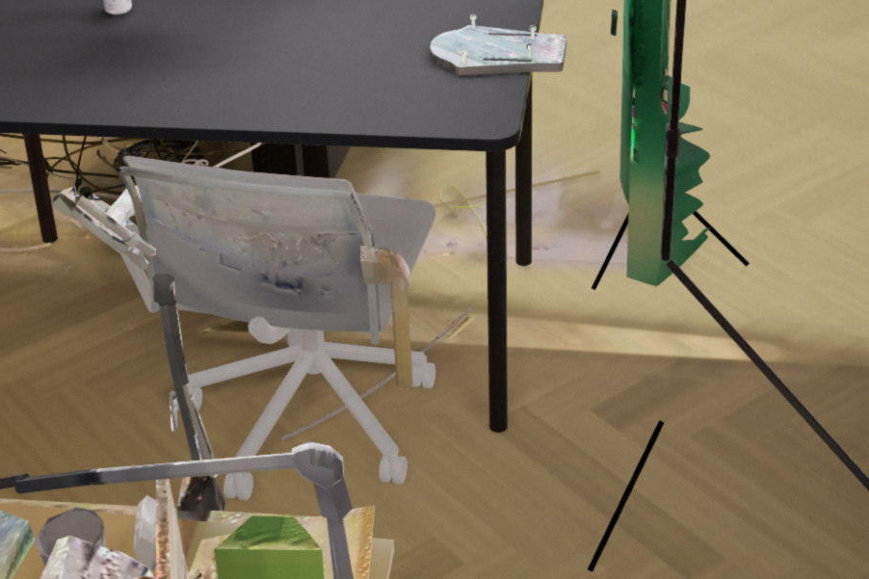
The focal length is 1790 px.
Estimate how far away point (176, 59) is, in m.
3.737
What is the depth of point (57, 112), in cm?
356.9
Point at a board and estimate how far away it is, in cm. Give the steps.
Location: (534, 52)
Edge pixels: (430, 44), (566, 44)
Size in pixels = 566 - 430 = 136 px
Actual size: about 27.7 cm
Distance from the camera = focal length * actual size / size in pixels = 1790 * 27.7 / 136 = 364.6 cm
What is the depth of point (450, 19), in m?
3.830
